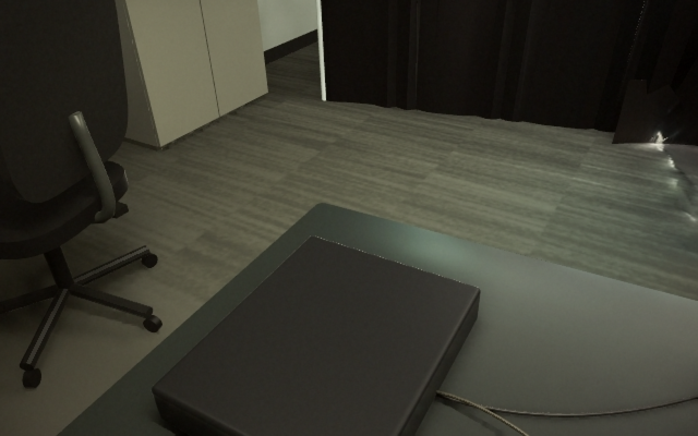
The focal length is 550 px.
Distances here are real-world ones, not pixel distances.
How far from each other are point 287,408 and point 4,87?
104.7cm

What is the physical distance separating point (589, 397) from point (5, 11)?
4.246 feet

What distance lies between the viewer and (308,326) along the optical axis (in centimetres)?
68.3

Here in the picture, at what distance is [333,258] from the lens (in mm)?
793

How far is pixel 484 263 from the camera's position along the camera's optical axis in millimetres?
863

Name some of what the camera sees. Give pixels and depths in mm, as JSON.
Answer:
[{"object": "dark grey flat box", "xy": [327, 322], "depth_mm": 688}]

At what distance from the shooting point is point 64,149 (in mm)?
1441

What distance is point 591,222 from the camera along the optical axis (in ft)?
7.41

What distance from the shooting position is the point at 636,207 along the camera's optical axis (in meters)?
2.34

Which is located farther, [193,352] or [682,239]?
[682,239]

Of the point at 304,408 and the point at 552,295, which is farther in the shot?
the point at 552,295

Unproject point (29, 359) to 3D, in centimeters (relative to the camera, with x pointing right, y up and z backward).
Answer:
(-92.5, -41.0, -160.8)

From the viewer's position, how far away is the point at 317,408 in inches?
22.93

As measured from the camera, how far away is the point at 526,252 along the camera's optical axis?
2.11 m

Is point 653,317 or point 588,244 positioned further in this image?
point 588,244

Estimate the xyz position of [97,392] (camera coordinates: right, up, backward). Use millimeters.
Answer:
(-731, -509, -1614)

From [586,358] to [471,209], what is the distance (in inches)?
67.01

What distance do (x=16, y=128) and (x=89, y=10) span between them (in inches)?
14.08
